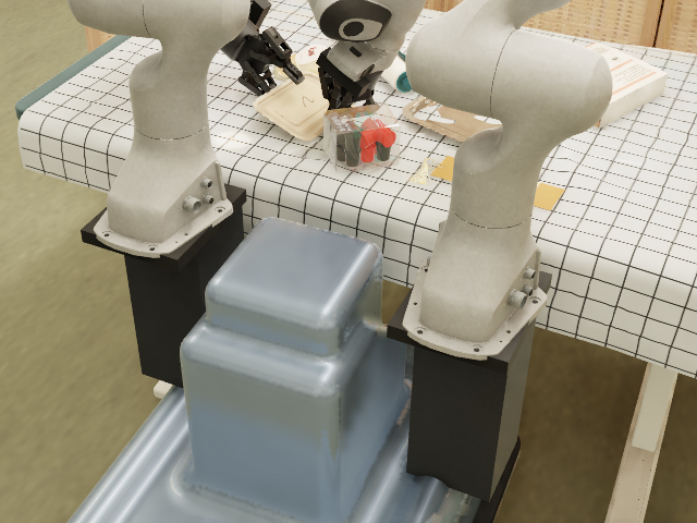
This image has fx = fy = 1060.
Would the clear plastic container seen at (358, 130) make it through a 0.3m-wide passage?

yes

